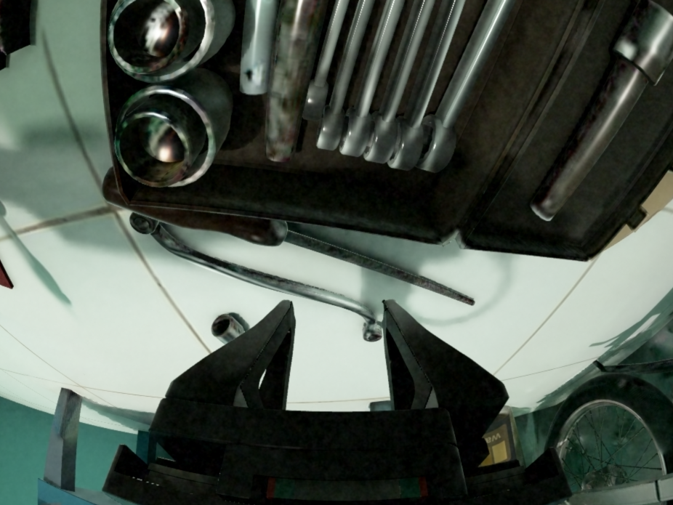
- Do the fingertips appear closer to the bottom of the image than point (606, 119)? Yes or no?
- Yes.
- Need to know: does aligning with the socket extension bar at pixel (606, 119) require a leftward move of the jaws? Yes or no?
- No.
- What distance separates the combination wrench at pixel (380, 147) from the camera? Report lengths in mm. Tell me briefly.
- 130 millimetres.
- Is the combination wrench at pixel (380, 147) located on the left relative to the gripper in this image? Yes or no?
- No.
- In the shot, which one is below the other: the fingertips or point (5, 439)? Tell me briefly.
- In the shot, point (5, 439) is below the fingertips.
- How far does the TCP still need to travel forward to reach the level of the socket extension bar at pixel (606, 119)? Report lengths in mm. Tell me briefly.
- Something like 15 millimetres.
